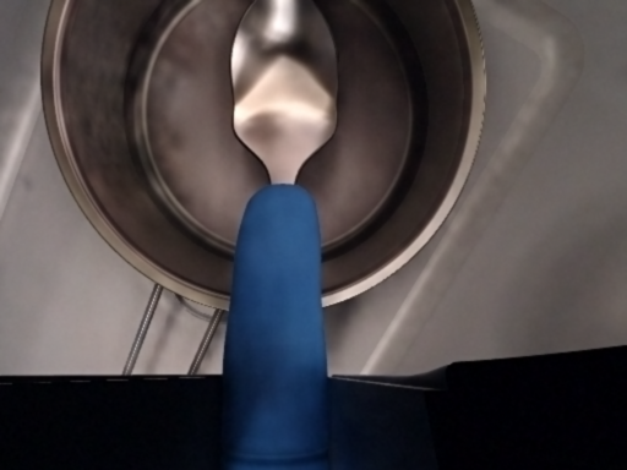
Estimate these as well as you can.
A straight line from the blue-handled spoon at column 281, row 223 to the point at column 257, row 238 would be 6 mm long.
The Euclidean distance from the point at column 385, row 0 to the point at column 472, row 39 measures 33 mm.
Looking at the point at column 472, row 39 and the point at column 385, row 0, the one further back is the point at column 385, row 0.
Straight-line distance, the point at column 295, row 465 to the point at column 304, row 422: 8 mm.
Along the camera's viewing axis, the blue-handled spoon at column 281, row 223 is 74 mm out.
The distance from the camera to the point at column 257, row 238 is 74 mm.
